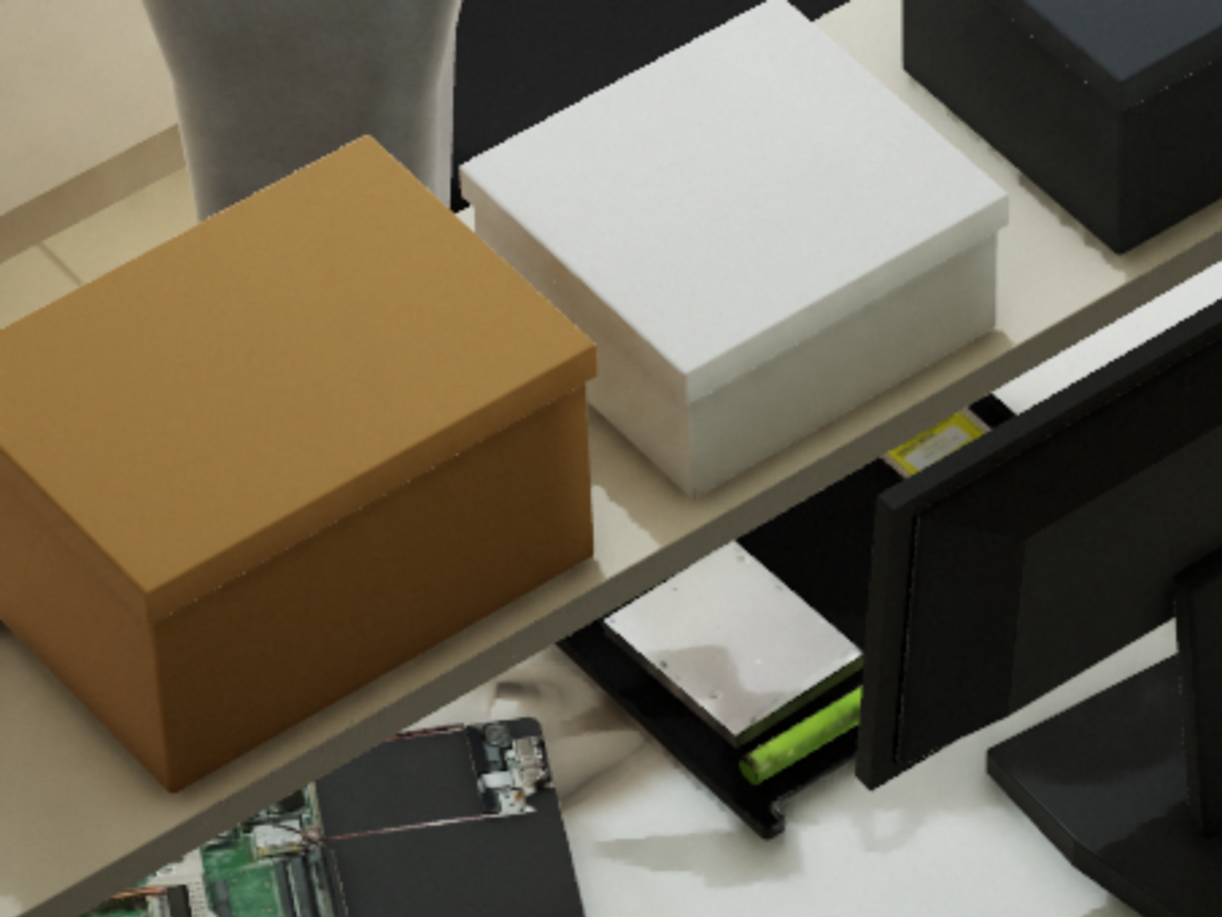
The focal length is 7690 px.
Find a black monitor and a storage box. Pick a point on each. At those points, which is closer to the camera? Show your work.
Black monitor: pixel (1096, 565), depth: about 439.6 cm
Storage box: pixel (840, 233), depth: about 388.9 cm
Compare the depths: 388.9 < 439.6
Closer: storage box
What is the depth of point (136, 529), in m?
3.669
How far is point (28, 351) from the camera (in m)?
3.749
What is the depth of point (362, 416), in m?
3.722
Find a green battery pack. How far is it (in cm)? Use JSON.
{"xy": [832, 724], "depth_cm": 466.2}
